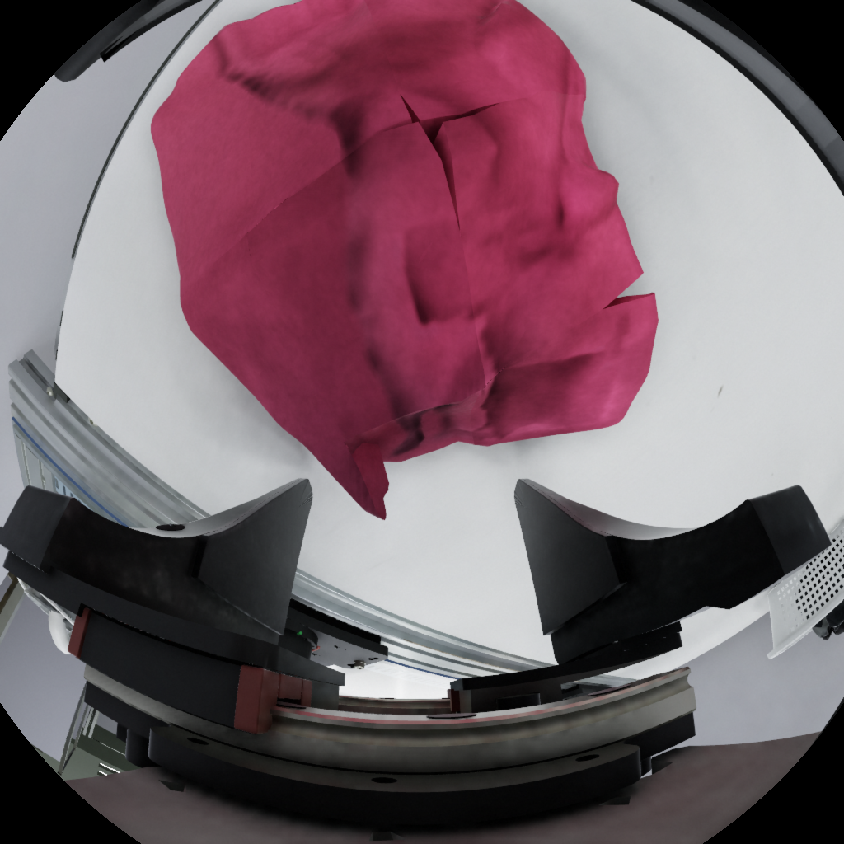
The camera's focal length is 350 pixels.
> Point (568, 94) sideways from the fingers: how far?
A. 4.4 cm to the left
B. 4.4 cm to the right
B
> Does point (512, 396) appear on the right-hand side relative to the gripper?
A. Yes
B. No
A
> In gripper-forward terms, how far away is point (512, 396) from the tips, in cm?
0.6 cm
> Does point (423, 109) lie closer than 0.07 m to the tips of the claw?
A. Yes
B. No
B
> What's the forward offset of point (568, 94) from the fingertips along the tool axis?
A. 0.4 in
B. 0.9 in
B
